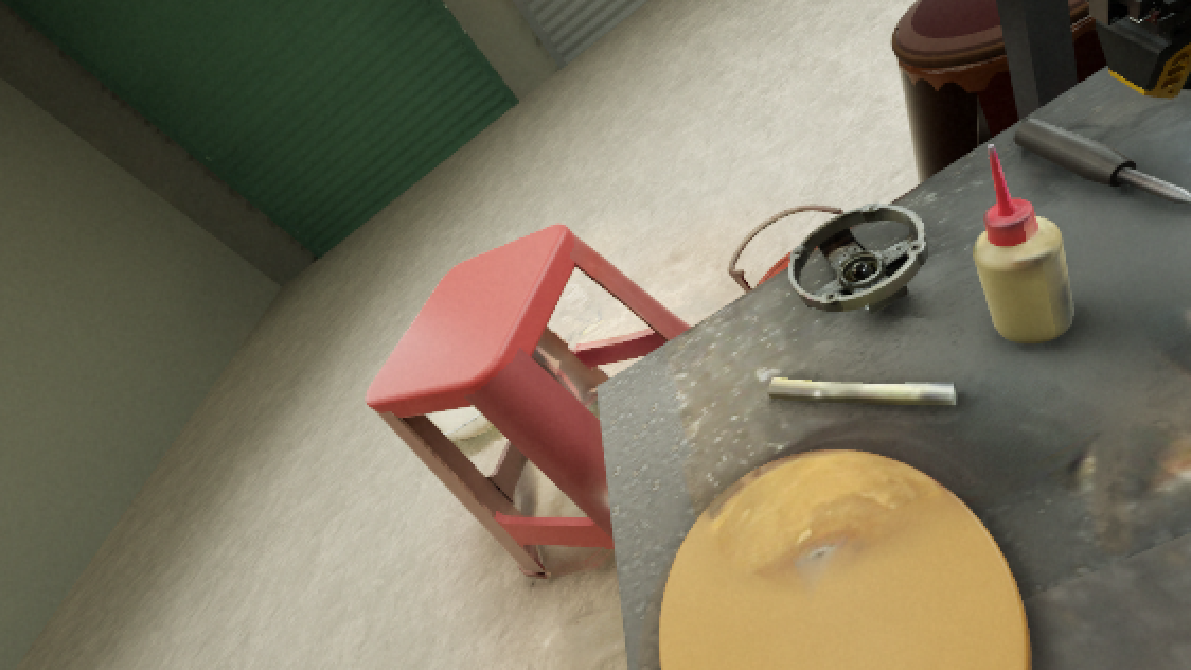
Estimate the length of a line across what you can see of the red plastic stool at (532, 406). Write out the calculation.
Actual span ≈ 47.1 cm
Edges: (459, 500), (633, 280)
Span in pixels = √((633 - 459)² + (500 - 280)²) = 280 px
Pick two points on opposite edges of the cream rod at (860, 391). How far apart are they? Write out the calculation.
Actual span ≈ 13.0 cm
Edges: (767, 389), (957, 394)
Span in pixels = √((957 - 767)² + (394 - 389)²) = 190 px
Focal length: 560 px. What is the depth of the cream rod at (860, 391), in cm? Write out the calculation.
Distance from the camera = focal length × actual span / span in pixels = 560 × 13.0 / 190 = 38.3 cm
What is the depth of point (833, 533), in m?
0.332
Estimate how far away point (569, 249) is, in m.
0.842
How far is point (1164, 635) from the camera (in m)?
0.239
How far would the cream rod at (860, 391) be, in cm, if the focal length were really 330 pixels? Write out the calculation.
Distance from the camera = focal length × actual span / span in pixels = 330 × 13.0 / 190 = 22.6 cm
